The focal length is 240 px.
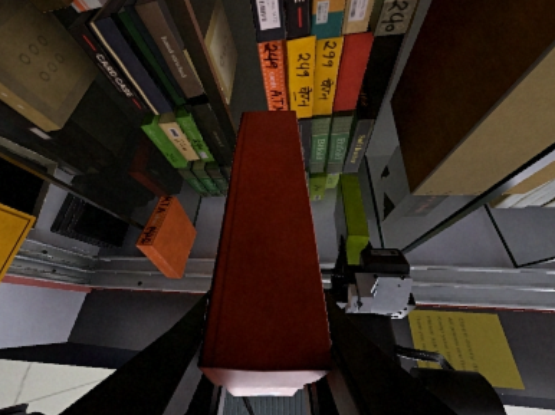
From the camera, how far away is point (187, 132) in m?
0.37

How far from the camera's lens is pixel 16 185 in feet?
1.20

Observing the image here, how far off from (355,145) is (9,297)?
2.034 ft

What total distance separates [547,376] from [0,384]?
5.701ft

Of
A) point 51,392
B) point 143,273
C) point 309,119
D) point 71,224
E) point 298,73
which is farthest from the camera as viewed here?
point 51,392

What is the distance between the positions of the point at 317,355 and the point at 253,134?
0.09m

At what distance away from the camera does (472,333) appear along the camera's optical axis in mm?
449

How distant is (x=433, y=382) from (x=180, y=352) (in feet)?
0.95

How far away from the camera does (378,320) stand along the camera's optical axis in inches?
10.85

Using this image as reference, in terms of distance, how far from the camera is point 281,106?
1.039ft

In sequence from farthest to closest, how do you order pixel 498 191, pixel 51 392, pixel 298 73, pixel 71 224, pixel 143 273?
pixel 51 392, pixel 143 273, pixel 71 224, pixel 298 73, pixel 498 191

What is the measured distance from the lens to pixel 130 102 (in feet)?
1.06

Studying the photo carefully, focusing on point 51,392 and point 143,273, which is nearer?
point 143,273

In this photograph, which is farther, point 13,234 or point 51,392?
point 51,392

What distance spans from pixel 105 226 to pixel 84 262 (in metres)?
0.09

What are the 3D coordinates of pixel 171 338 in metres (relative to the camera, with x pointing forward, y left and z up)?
(0.055, 0.024, -0.029)

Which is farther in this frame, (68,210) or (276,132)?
(68,210)

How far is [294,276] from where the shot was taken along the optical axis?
2.57 inches

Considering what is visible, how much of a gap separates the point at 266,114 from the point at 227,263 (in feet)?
0.29

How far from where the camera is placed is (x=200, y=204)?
58.6 cm

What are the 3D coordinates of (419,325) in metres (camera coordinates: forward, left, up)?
(0.461, -0.253, -0.209)

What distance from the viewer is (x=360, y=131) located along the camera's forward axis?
13.40 inches

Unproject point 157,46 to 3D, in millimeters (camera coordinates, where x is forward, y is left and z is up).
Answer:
(242, 131, 175)
